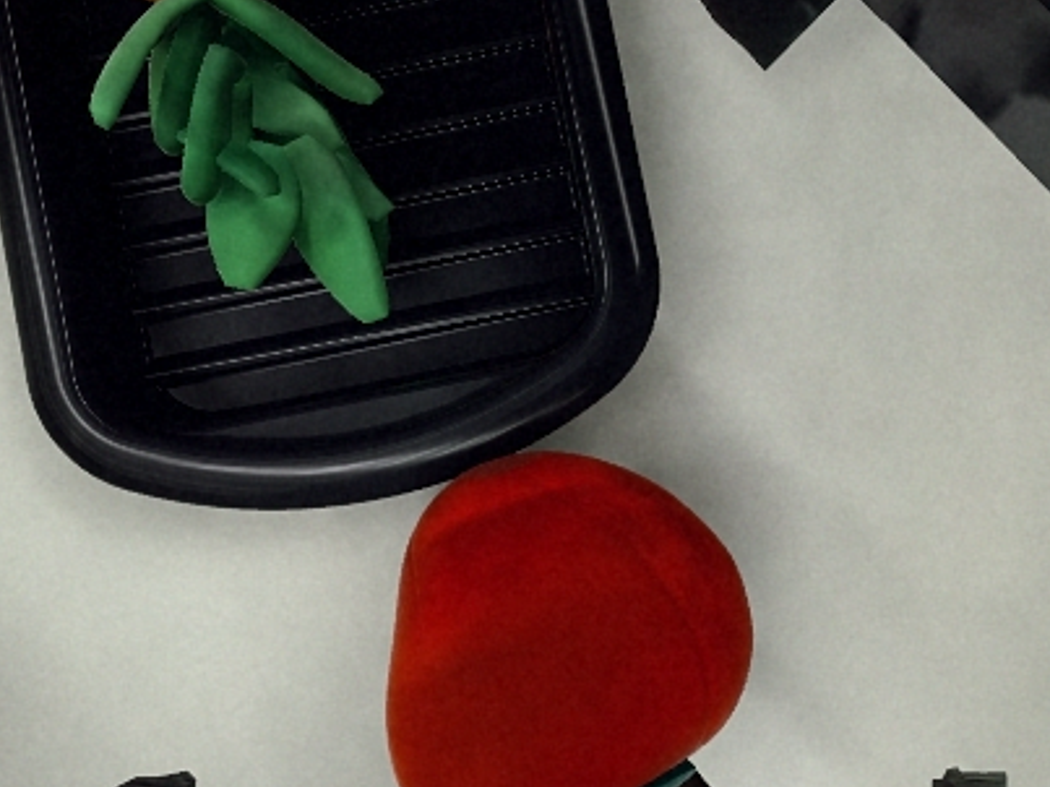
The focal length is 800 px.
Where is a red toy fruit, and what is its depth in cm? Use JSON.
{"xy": [551, 603], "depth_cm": 14.6}
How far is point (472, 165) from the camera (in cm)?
21.7
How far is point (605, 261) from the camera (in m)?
0.187
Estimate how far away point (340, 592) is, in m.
0.216
